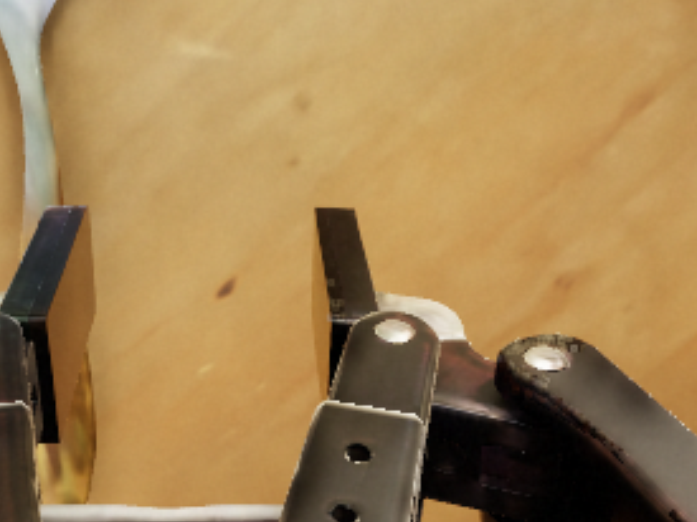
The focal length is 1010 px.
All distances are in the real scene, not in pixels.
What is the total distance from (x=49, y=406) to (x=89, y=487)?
0.145 m

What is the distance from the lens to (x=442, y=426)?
13.1 centimetres

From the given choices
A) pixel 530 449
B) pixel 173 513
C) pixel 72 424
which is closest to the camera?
pixel 173 513

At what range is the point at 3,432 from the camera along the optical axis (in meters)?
0.105

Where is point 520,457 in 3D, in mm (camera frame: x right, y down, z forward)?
(22, 25, 133)

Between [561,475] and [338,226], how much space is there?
52 millimetres

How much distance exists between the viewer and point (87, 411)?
26.5 cm

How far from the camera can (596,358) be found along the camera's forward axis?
0.131m

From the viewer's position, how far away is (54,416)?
14.4cm

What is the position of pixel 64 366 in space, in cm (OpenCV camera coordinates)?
(-4.2, 1.6, 14.9)

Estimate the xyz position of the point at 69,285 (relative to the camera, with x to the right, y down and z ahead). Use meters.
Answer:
(-0.043, 0.004, 0.153)

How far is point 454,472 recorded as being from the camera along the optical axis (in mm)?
134

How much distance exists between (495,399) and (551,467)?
11mm

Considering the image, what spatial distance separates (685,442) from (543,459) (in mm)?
20

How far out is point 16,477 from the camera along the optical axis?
9.9cm

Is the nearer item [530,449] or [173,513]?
[173,513]

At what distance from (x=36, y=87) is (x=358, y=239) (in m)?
0.094

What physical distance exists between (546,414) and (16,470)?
0.201 feet

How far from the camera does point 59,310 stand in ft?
0.477

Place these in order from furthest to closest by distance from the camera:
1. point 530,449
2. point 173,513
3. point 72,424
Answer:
point 72,424
point 530,449
point 173,513

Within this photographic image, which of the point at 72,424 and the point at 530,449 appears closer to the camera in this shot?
the point at 530,449

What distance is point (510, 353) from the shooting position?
0.429 feet
